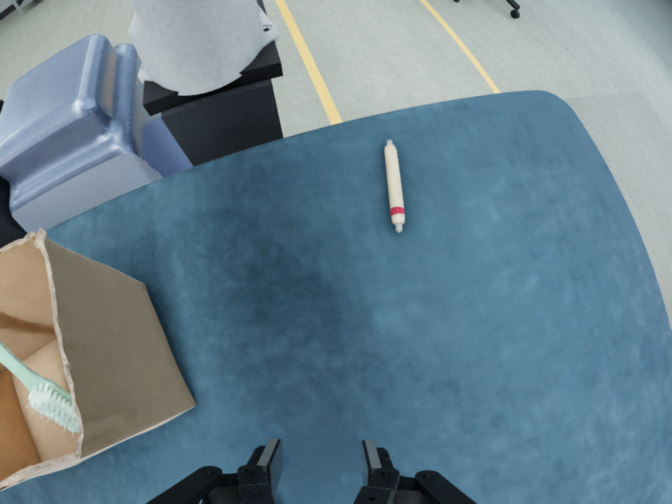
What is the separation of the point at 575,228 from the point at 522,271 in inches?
3.77

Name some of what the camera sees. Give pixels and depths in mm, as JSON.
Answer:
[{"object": "beige pen-like stick", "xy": [394, 212], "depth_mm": 305}, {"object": "light green brush", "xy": [61, 405], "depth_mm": 207}]

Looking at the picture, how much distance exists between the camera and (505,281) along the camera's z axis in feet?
0.980

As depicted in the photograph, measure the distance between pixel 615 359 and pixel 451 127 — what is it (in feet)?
1.042

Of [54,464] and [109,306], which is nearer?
[54,464]

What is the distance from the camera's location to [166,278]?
29.7 cm

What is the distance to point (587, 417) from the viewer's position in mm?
257

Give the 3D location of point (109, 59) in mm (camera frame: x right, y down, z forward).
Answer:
(-361, -308, 405)

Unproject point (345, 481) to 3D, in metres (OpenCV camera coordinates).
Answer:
(0.008, 0.195, 0.248)

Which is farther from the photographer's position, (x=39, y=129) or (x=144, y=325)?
(x=39, y=129)

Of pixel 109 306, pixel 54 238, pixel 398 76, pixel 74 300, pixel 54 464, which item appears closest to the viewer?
pixel 54 464

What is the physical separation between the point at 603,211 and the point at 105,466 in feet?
2.012

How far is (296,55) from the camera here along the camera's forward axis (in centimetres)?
134.6

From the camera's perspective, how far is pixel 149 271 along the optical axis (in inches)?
11.75

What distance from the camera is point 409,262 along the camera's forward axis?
303mm

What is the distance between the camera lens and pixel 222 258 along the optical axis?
0.994 ft

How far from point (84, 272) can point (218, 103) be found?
0.864ft

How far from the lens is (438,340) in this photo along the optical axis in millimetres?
283
